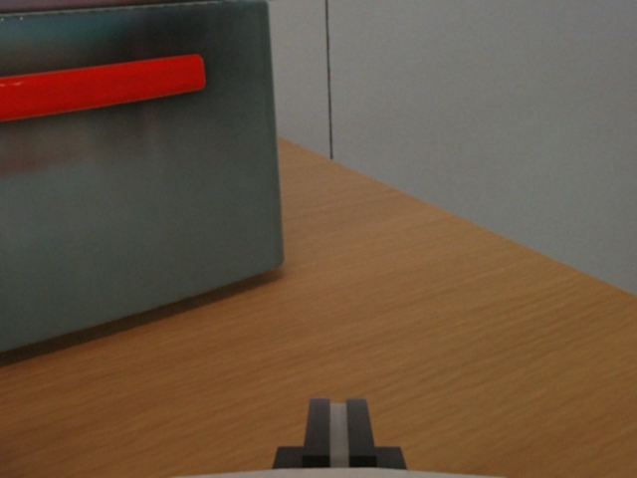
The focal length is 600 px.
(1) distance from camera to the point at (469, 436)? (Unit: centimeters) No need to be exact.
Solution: 30
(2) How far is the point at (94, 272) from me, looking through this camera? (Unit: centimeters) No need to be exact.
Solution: 37
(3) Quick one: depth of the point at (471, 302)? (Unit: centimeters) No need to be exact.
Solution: 42
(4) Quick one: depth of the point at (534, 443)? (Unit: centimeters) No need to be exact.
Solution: 29
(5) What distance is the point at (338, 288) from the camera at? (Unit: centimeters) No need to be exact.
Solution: 45
